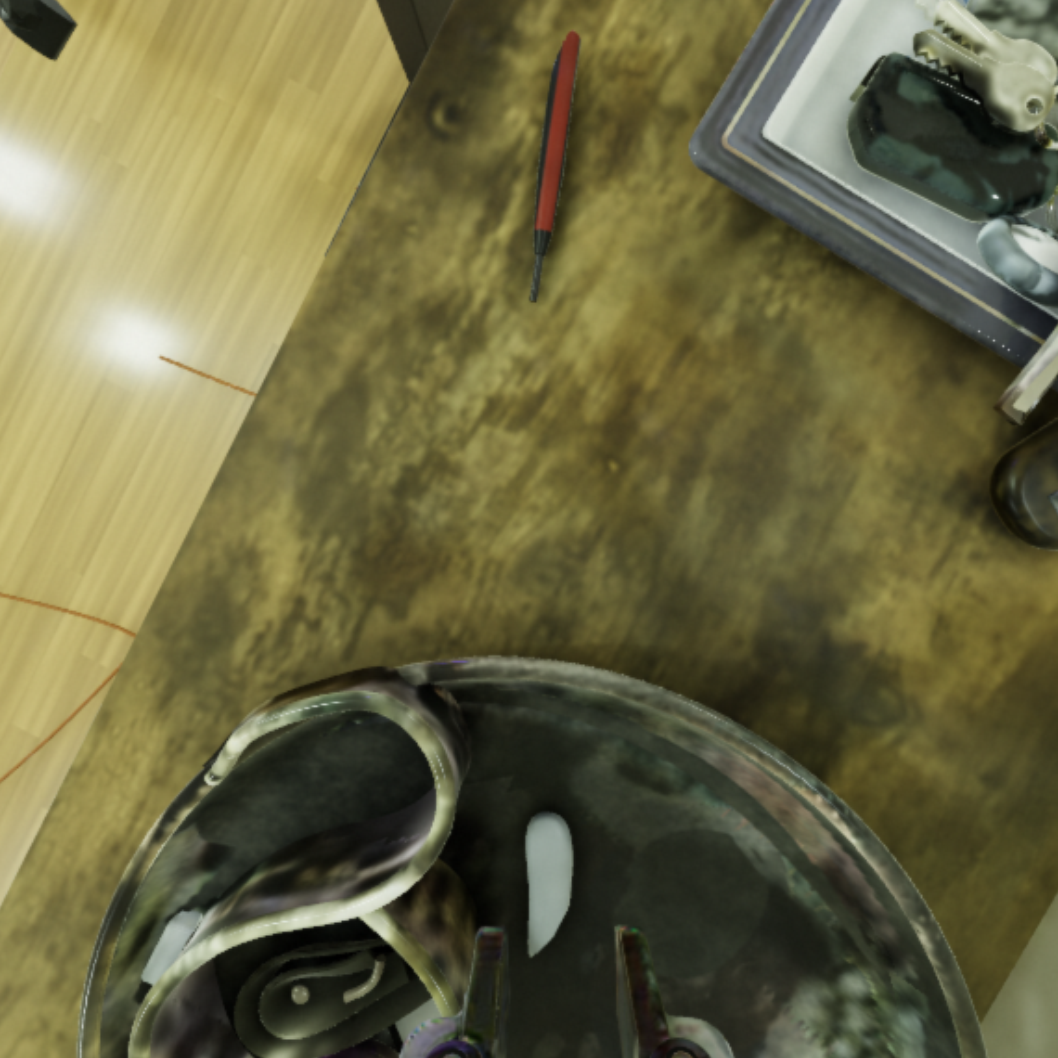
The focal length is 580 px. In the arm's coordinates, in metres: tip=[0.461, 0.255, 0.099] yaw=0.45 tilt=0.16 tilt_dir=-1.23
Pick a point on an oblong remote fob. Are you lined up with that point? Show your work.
Oblong remote fob: pixel (925, 104)
Where the gripper would land: (560, 839)
Gap right in the image ≈ 0.116 m
Gap up in the image ≈ 0.243 m
Image right, in the arm's axes = (cos(yaw), sin(yaw)) = (cos(0.45), sin(0.45)) = (0.900, 0.435)
Image up, in the arm's axes = (-sin(yaw), cos(yaw)) = (-0.435, 0.900)
Move = gap right × image right + gap up × image up = 0.116 × (0.900, 0.435) + 0.243 × (-0.435, 0.900) = (-0.001, 0.269) m
Goal = tip + move = (0.461, 0.255) + (-0.001, 0.269) = (0.460, 0.524) m
Distance to move = √((-0.001)² + 0.269²) = 0.269 m
Lined up (within 0.02 m)? 0.269 ≥ 0.02, so no
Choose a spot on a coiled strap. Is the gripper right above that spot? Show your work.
Coiled strap: pixel (385, 986)
Where the gripper would land: (560, 839)
Gap right in the image ≈ -0.060 m
Gap up in the image ≈ -0.053 m
Image right, in the arm's axes = (cos(yaw), sin(yaw)) = (cos(0.45), sin(0.45)) = (0.900, 0.435)
Image up, in the arm's axes = (-sin(yaw), cos(yaw)) = (-0.435, 0.900)
Move = gap right × image right + gap up × image up = -0.060 × (0.900, 0.435) + (-0.053) × (-0.435, 0.900) = (-0.031, -0.074) m
Goal = tip + move = (0.461, 0.255) + (-0.031, -0.074) = (0.430, 0.181) m
Distance to move = √((-0.031)² + (-0.074)²) = 0.080 m
Lined up (within 0.02 m)? 0.080 ≥ 0.02, so no
